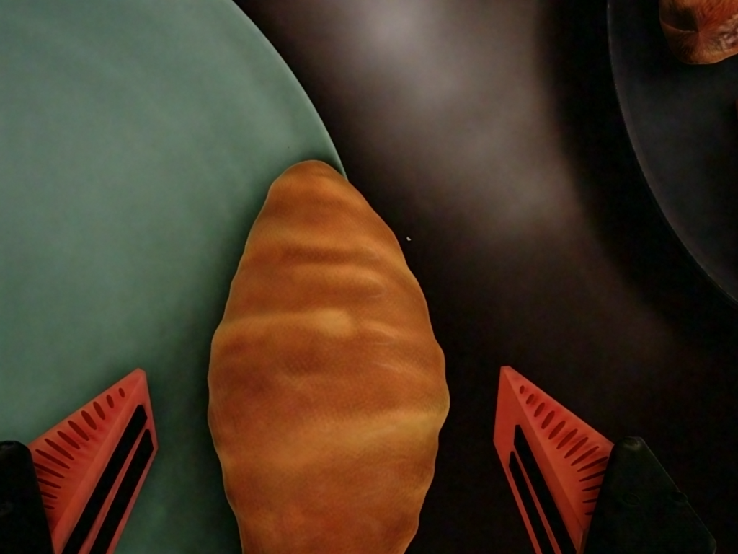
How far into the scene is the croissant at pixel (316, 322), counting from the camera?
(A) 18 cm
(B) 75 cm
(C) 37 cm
(A) 18 cm
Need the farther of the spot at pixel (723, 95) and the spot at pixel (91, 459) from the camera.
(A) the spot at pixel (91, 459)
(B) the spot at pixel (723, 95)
(B) the spot at pixel (723, 95)
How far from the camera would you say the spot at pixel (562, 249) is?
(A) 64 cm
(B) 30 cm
(B) 30 cm
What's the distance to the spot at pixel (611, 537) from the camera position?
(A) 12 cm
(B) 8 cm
(A) 12 cm
